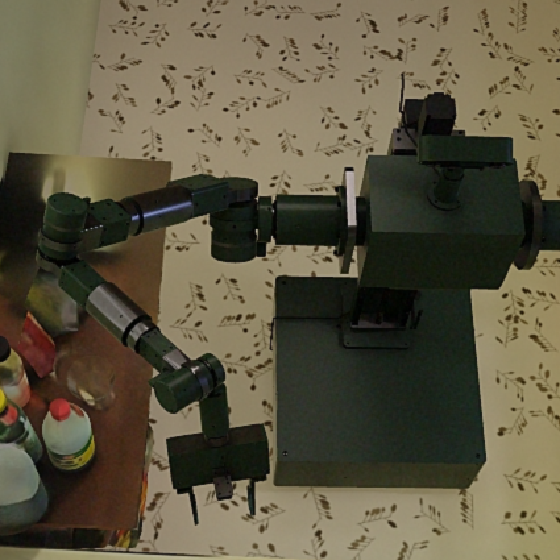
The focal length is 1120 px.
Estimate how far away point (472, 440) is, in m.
2.737
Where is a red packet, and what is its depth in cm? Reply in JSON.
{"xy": [29, 340], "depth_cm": 212.8}
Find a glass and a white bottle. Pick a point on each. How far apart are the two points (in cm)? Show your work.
Glass: pixel (90, 369), depth: about 215.7 cm
White bottle: pixel (62, 439), depth: about 193.8 cm
Difference in the image plane: about 11.1 cm
Depth difference = 215.7 - 193.8 = 21.9 cm
Total distance = sqrt(difference in the image plane^2 + depth difference^2) = sqrt(11.1^2 + 21.9^2) = 24.6 cm
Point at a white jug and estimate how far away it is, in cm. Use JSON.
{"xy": [7, 505], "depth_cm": 189.9}
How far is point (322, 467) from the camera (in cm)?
272.8
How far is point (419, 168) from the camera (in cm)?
200.1
